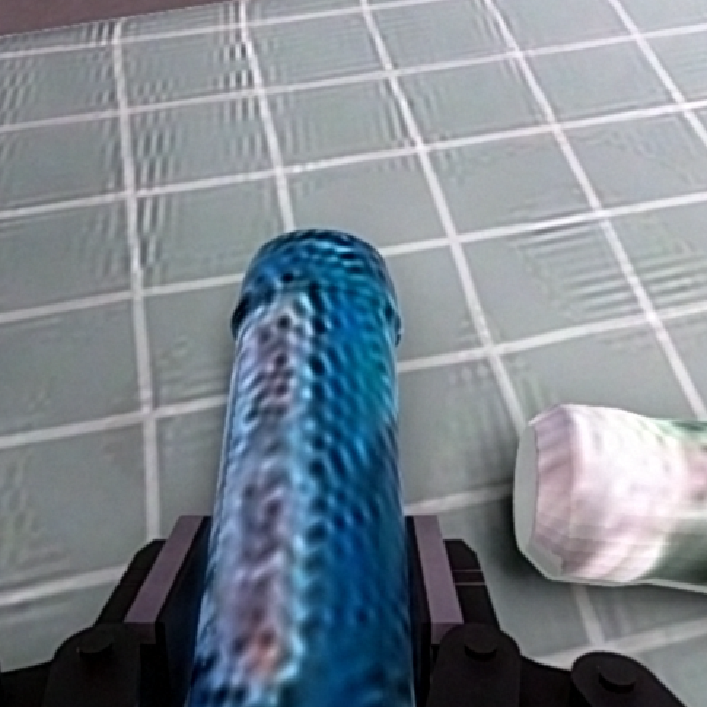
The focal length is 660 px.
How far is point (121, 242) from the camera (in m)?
0.206
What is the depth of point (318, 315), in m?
0.144
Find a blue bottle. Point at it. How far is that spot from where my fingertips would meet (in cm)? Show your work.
Where the fingertips would meet: pixel (309, 567), depth ~ 13.9 cm
Blue bottle: pixel (315, 483), depth ~ 12.4 cm
Forward = object depth - fingertip depth = 12.4 - 13.9 = -1.5 cm
Right of the fingertips ~ 0.2 cm
Down from the fingertips ~ -2.1 cm
Distance = sqrt(forward**2 + right**2 + down**2) = sqrt((-1.5)**2 + 0.2**2 + (-2.1)**2) = 2.6 cm
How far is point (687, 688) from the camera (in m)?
0.145
